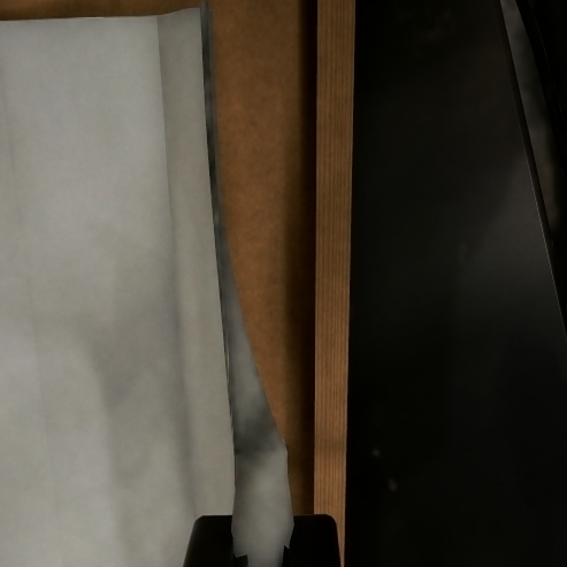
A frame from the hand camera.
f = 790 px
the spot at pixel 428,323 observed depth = 21.4 cm.
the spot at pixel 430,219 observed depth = 20.5 cm.
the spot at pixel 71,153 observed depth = 18.5 cm.
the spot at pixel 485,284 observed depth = 21.0 cm.
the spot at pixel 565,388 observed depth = 21.8 cm.
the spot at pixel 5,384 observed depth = 21.1 cm.
